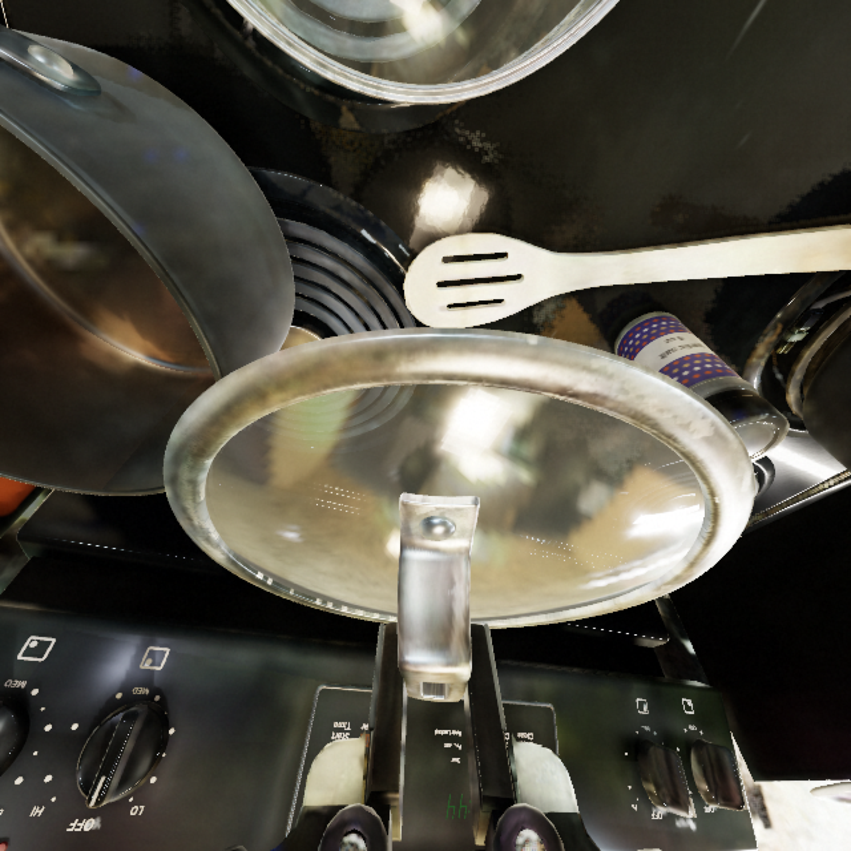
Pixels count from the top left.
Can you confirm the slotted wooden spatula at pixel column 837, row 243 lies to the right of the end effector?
Yes
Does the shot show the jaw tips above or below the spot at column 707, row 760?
Above
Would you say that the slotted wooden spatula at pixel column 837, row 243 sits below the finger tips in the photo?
No
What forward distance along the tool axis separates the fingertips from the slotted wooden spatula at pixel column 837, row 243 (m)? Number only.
0.168
